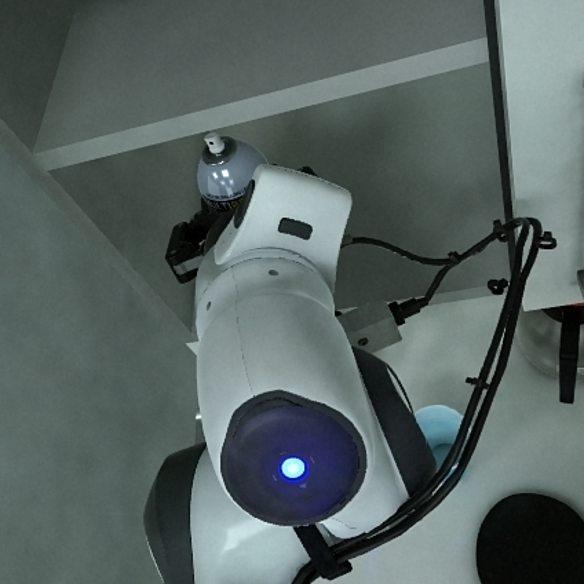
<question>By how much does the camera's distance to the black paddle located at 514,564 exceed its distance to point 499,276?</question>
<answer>31.7cm</answer>
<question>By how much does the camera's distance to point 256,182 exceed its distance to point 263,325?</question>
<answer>6.2cm</answer>
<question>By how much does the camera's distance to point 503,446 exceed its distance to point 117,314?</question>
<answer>48.9cm</answer>
